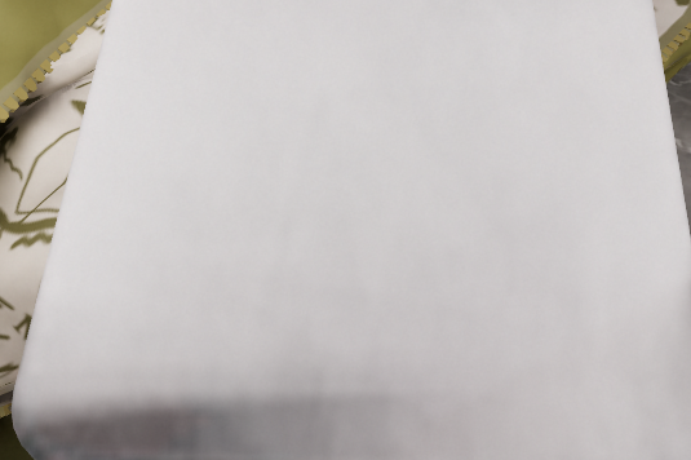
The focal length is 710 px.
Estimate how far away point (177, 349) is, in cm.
8.1
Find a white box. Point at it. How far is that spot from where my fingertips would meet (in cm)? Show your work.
Where the fingertips would meet: at (327, 308), depth: about 9.4 cm
White box: at (359, 127), depth: about 9.4 cm
Forward = object depth - fingertip depth = 9.4 - 9.4 = 0.0 cm
Right of the fingertips: about 0.4 cm
Down from the fingertips: about -2.4 cm
Straight-line distance = sqrt(forward^2 + right^2 + down^2) = sqrt(0.0^2 + 0.4^2 + (-2.4)^2) = 2.4 cm
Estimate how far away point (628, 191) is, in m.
0.090
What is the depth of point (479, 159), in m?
0.092
